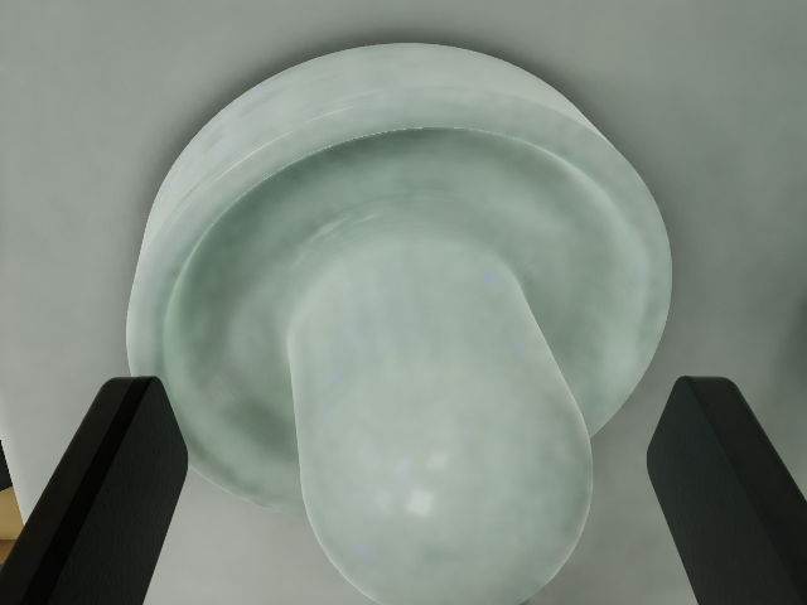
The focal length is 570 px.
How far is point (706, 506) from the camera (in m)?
0.07
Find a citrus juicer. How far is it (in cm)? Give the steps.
Position in the image: (347, 309)
Edges: (306, 517), (494, 56)
Size in pixels = √((494 - 306)² + (517 - 56)²) = 498 px
Actual size ≈ 7.2 cm
Depth = focal length × actual size / size in pixels = 570 × 7.2 / 498 = 8.2 cm
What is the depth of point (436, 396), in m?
0.07
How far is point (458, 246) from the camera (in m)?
0.10
